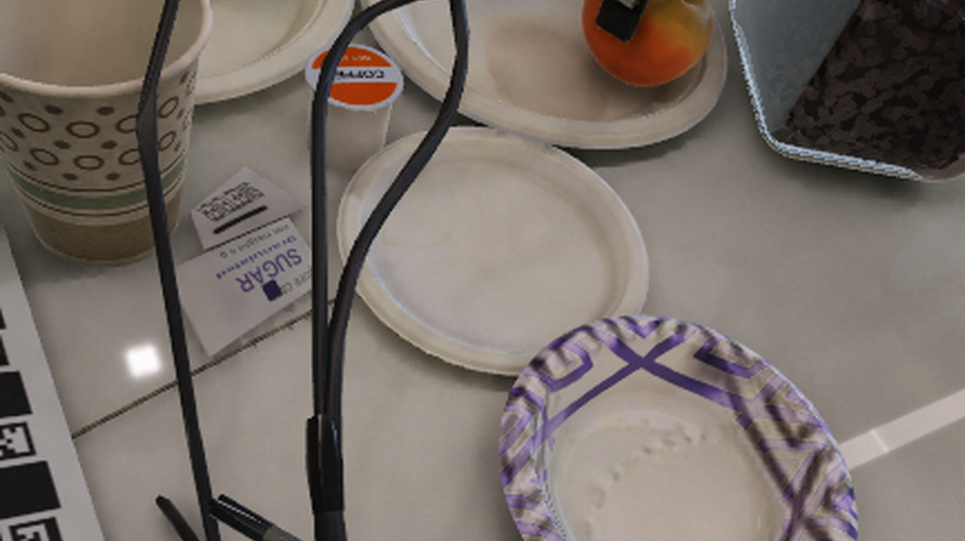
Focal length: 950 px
**I'd like to know the width of the small white packet at pixel [246, 192]. Reply in plain English.**
I'd say 41 millimetres.

**The purple patterned paper plate at pixel [631, 421] — depth? Reply in plain English.**
431 millimetres from the camera.

**The small white packet at pixel [246, 192] — depth? Reply in plain English.**
440 millimetres or so.

**Please report the distance between the lens and the sugar packets at pixel [210, 281]. Reply in plain English.**
Around 407 millimetres.

